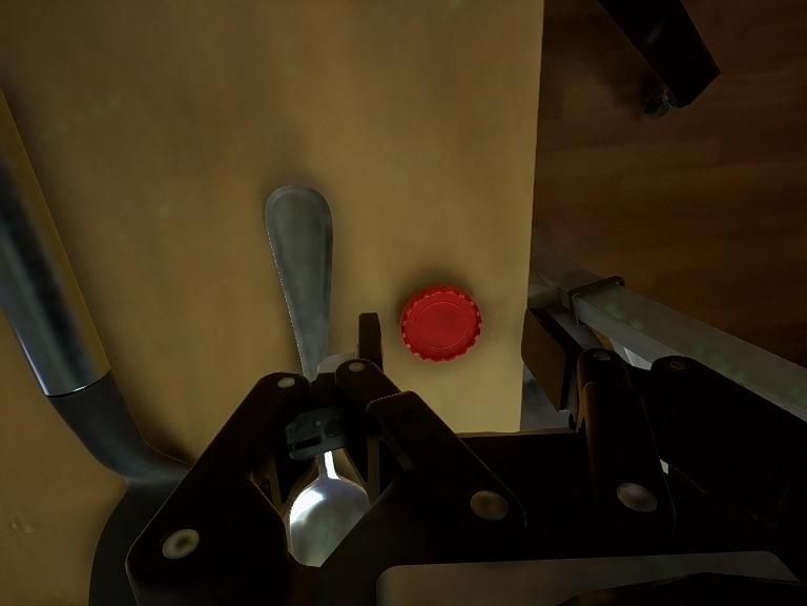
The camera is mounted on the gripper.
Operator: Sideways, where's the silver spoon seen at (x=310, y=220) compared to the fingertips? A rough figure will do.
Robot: Left: 0.05 m
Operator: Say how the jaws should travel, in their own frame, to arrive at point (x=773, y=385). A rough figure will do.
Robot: Right: 0.24 m, down: 0.09 m, forward: 0.08 m
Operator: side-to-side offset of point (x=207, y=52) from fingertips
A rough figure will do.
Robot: Left: 0.08 m
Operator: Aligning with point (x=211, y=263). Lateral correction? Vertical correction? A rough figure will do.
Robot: Left: 0.09 m, up: 0.03 m
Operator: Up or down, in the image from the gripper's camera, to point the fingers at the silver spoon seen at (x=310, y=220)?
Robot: Up
